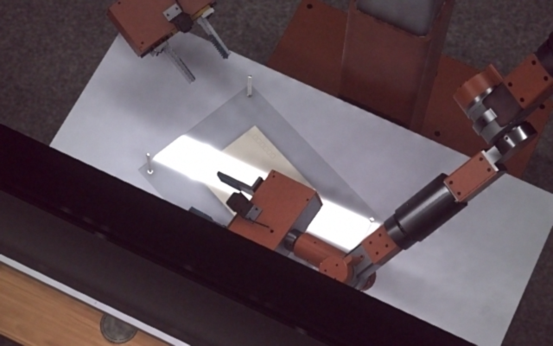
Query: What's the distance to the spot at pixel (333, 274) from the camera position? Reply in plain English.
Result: It's 2.04 meters away.
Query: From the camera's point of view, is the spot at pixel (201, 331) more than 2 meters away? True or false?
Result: False
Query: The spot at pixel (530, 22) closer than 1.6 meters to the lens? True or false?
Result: False
